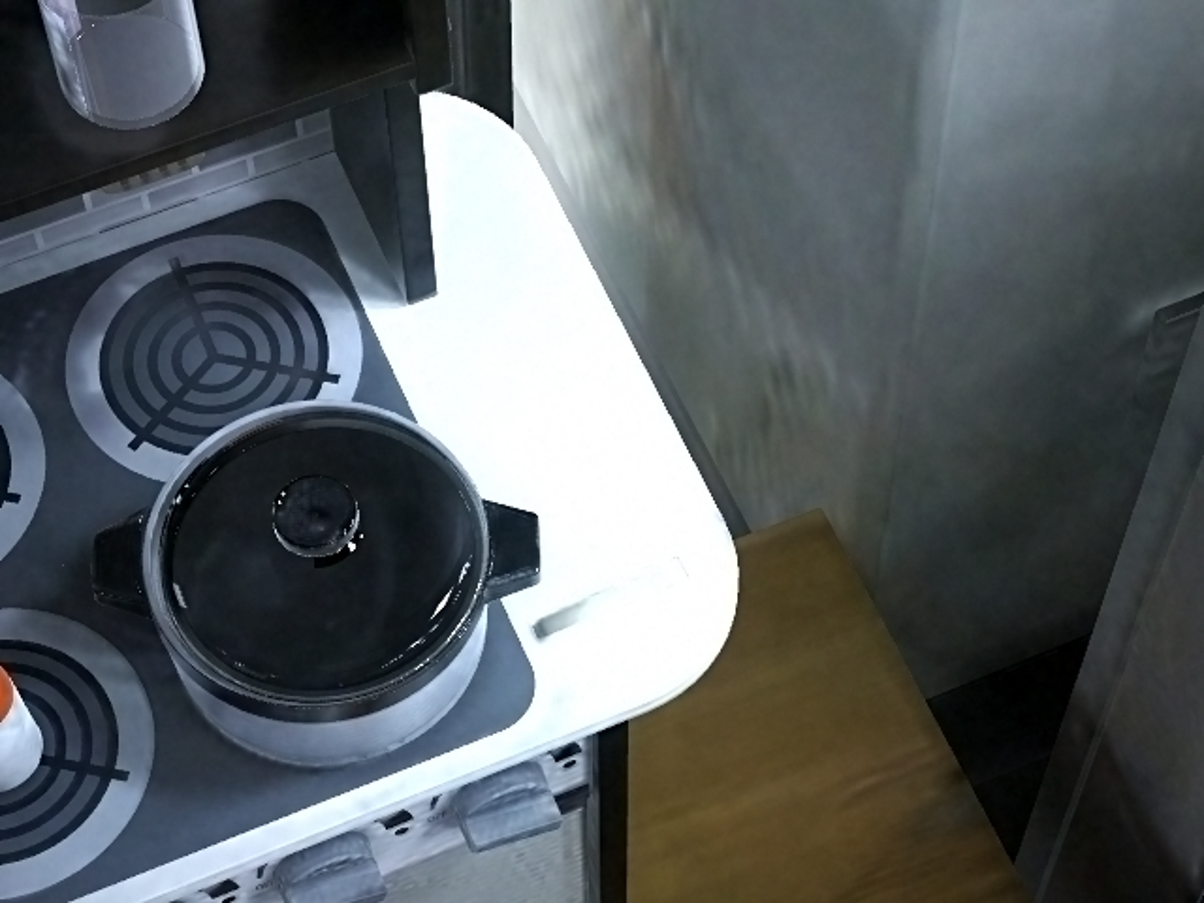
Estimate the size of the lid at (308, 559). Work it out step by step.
Actual size ~ 11.8 cm
Edges: (158, 559), (491, 559)
Size in pixels = 491 - 158 = 333 px
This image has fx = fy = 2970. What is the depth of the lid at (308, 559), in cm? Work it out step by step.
Depth = focal length * actual size / size in pixels = 2970 * 11.8 / 333 = 105.2 cm
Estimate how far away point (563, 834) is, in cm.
122.3
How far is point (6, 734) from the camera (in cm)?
105.6
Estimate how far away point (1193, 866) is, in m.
1.643
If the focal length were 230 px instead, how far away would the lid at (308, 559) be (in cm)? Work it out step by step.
Depth = focal length * actual size / size in pixels = 230 * 11.8 / 333 = 8.2 cm
